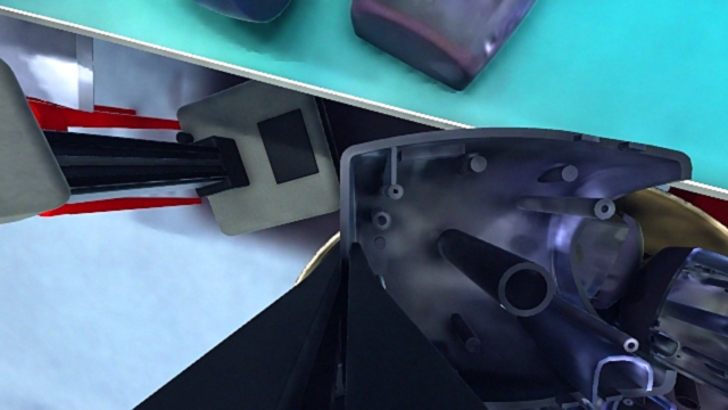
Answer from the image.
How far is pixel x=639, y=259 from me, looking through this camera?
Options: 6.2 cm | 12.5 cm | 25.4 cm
25.4 cm
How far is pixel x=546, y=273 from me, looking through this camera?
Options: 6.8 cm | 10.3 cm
6.8 cm
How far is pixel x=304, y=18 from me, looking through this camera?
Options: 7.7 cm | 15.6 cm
15.6 cm
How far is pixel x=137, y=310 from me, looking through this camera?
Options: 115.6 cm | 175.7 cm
115.6 cm
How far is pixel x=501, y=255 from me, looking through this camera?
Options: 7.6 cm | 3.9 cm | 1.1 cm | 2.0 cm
7.6 cm
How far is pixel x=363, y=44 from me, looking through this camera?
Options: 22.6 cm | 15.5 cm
15.5 cm
